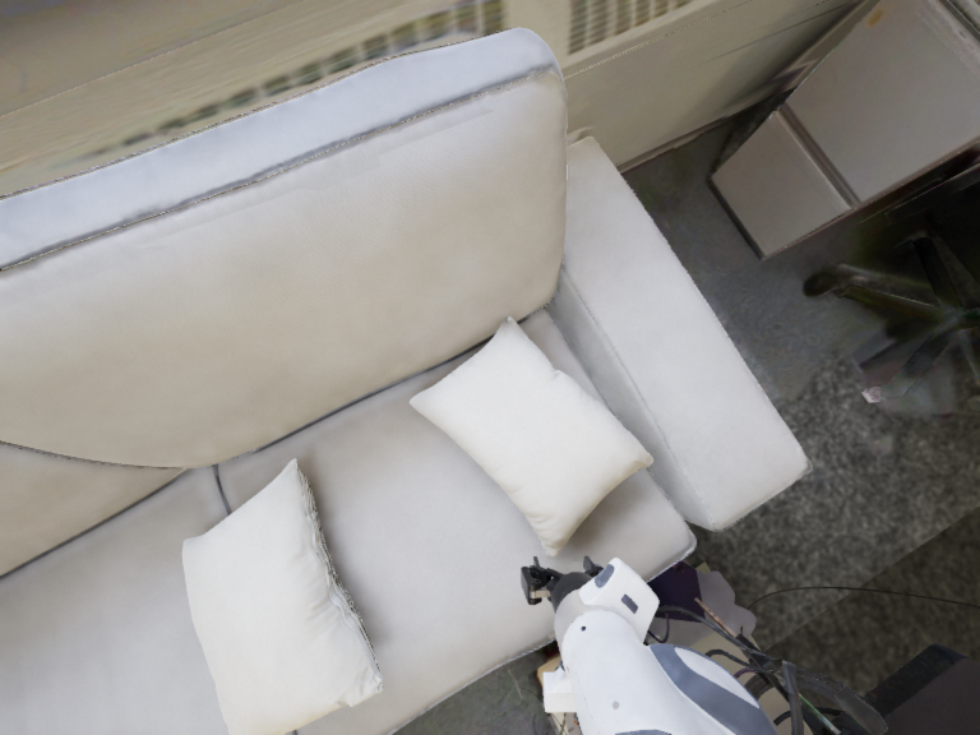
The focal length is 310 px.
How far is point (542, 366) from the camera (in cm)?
60.4
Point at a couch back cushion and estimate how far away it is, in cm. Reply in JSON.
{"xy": [208, 250], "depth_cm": 36.2}
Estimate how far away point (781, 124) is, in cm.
96.0
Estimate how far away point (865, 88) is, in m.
0.768
